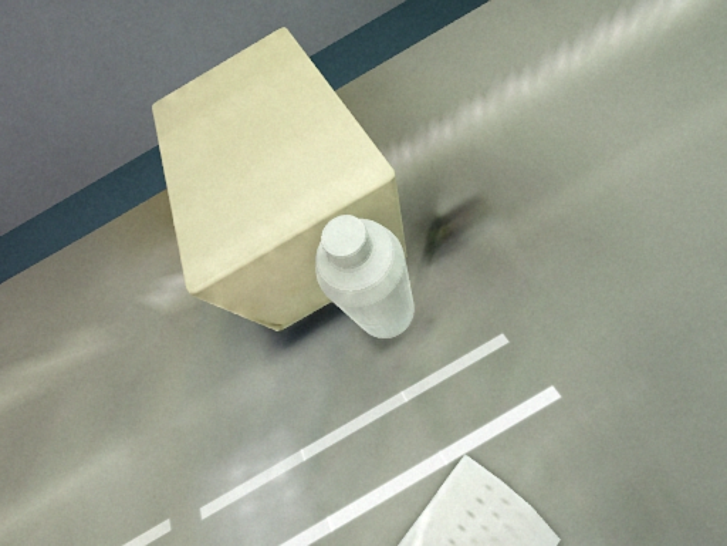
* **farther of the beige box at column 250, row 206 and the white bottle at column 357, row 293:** beige box
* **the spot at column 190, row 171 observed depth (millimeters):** 297
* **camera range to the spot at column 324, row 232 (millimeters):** 191
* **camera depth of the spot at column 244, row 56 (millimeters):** 359
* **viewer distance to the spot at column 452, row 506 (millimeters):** 276
